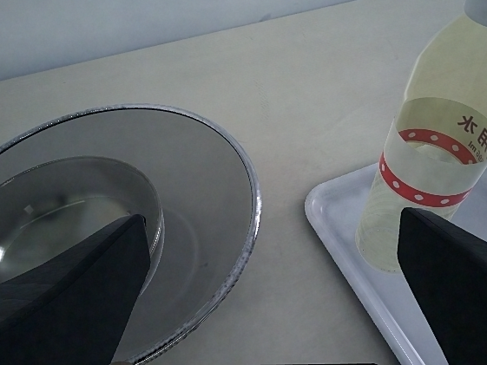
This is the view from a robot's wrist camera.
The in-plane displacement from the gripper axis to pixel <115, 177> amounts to 12.7cm left and 4.9cm down.
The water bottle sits 11.0cm from the gripper's fingertips.
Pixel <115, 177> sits 21.3cm from the gripper's fingertips.
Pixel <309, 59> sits 42.9cm from the gripper's fingertips.
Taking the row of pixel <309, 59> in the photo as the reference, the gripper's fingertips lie below it.
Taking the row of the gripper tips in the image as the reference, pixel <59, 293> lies below it.
